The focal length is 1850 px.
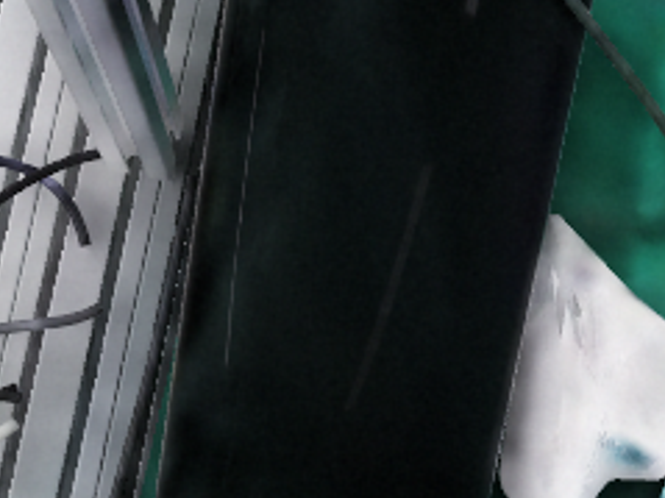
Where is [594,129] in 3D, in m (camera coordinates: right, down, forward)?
(0.111, -0.052, 0.813)

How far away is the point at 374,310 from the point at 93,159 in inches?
6.35

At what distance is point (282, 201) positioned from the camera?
71.5cm

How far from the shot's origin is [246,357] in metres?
0.70

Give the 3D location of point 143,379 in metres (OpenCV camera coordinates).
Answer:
(-0.080, 0.056, 0.789)

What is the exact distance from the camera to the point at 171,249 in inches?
31.99

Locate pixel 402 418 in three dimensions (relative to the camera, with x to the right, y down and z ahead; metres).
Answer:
(0.025, 0.063, 0.711)

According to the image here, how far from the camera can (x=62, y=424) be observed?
0.80 metres

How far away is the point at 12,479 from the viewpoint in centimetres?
79.2

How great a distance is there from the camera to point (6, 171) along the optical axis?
2.692ft

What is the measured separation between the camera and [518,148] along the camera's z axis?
74.7 cm

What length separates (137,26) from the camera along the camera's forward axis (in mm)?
674

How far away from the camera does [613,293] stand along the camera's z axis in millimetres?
774
